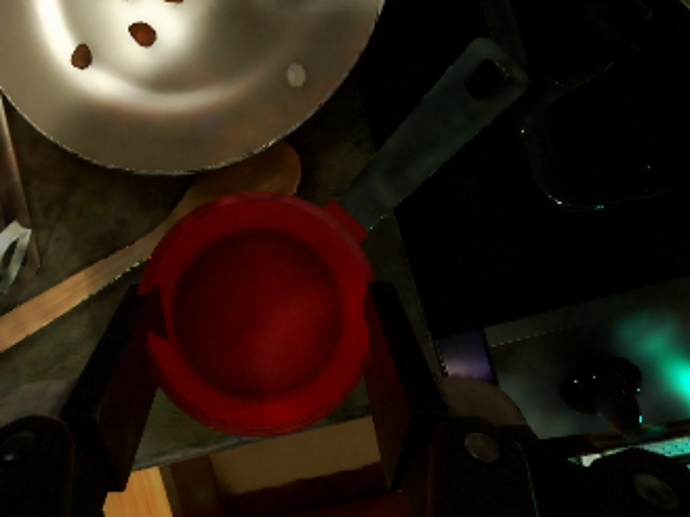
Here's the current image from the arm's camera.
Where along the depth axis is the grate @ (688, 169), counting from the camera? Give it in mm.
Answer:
The camera is 216 mm from the grate @ (688, 169).
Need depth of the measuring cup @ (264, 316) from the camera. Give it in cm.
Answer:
11.5 cm, roughly.
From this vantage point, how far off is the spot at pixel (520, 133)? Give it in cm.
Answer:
Around 22.9 cm.
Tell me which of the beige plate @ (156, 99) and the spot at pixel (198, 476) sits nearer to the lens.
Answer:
The beige plate @ (156, 99) is closest.
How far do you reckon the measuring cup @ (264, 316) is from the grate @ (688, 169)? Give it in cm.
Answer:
About 21.0 cm apart.
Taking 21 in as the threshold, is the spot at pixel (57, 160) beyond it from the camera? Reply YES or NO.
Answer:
NO
